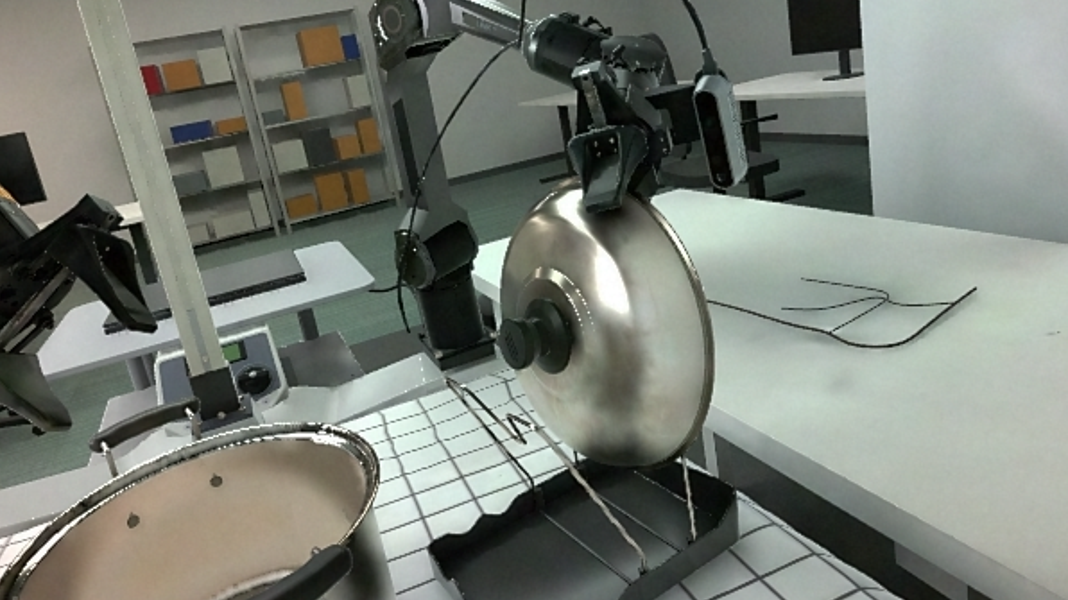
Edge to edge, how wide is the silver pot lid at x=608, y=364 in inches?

About 5.4 inches.

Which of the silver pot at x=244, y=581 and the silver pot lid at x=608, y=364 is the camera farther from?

The silver pot.

